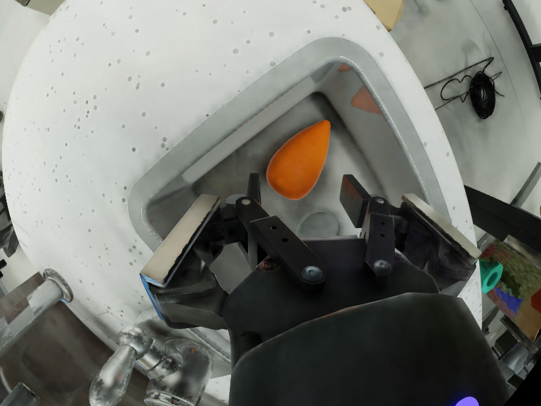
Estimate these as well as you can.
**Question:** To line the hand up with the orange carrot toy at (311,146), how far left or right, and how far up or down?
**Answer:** I'd say 1 cm to the right and 2 cm up.

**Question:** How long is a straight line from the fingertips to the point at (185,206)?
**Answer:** About 9 cm from the point at (185,206).

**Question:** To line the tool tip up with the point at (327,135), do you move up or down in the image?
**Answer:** Shift up.

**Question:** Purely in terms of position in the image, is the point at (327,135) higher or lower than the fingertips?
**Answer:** In the image, the point at (327,135) appears higher than the fingertips.

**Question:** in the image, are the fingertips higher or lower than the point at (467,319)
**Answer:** In the image, the fingertips appear higher than the point at (467,319).

